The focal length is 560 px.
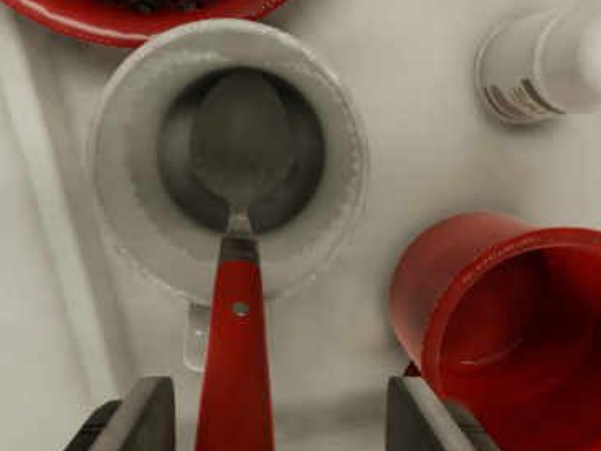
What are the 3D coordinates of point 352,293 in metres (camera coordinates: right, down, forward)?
(0.025, 0.033, 0.267)

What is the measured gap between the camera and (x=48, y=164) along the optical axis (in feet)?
0.73

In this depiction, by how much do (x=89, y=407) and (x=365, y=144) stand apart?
20.6 cm

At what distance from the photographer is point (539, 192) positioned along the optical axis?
0.27m

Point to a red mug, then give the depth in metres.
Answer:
(562, 370), 0.242 metres

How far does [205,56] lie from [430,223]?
0.426ft

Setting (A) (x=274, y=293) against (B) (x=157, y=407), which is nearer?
(B) (x=157, y=407)

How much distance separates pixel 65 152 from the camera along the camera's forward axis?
0.23 metres

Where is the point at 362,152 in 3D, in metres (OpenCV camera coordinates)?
(0.017, -0.020, 0.160)

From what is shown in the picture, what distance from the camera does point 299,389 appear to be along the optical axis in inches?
10.78

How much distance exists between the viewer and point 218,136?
0.23 meters

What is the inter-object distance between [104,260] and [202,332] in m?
0.09

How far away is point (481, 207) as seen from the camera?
0.867 feet

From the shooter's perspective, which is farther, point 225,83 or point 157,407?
point 225,83

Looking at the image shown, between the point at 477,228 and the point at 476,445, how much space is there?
0.14 meters

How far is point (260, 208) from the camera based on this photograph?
250 mm

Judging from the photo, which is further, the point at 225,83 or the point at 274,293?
the point at 225,83

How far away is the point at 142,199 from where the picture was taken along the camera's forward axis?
0.20 meters

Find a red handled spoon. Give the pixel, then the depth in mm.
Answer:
(222,144), 226 mm
